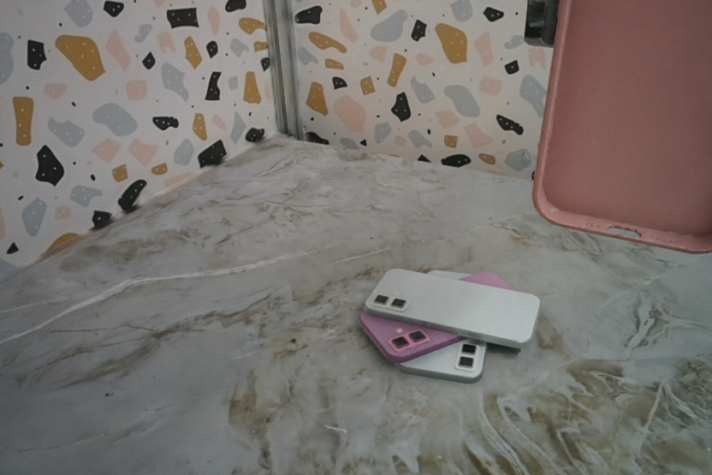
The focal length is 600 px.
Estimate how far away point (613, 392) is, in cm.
46.2
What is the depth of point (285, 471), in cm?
40.1
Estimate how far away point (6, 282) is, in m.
0.608
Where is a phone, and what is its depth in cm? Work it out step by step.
Location: (407, 297)
Edges: (373, 287), (536, 323)
Apparent size = √((536 - 373)² + (323 - 287)²) = 167 px
Physical size ≈ 14.7 cm
Distance = focal length · physical size / apparent size = 600 · 14.7 / 167 = 52.8 cm
